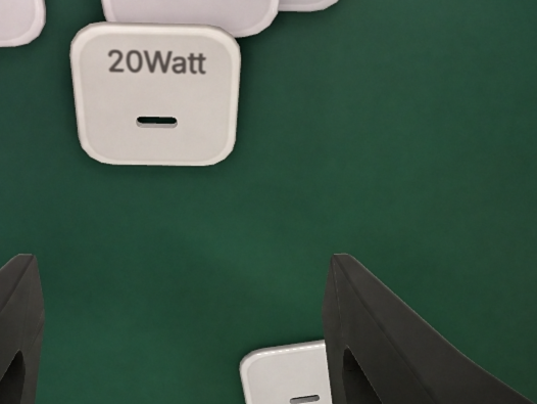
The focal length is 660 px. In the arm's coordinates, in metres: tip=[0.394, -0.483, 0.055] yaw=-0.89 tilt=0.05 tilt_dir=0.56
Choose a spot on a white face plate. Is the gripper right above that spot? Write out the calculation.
White face plate: pixel (142, 81)
Going straight down, the gripper lands at: (182, 163)
Offset right in the picture ~ -0.008 m
Offset up in the picture ~ 0.021 m
Picture right, in the arm's axes = (cos(yaw), sin(yaw)) = (cos(-0.89), sin(-0.89)) = (0.629, -0.777)
Picture up, in the arm's axes = (-sin(yaw), cos(yaw)) = (0.777, 0.629)
Move = offset right * picture right + offset up * picture up = -0.008 * (0.629, -0.777) + 0.021 * (0.777, 0.629) = (0.011, 0.019) m
Goal = tip + move = (0.394, -0.483) + (0.011, 0.019) = (0.405, -0.464) m
Distance to move = sqrt(0.011**2 + 0.019**2) = 0.022 m
Lined up (within 0.02 m)? 0.022 >= 0.02, so no
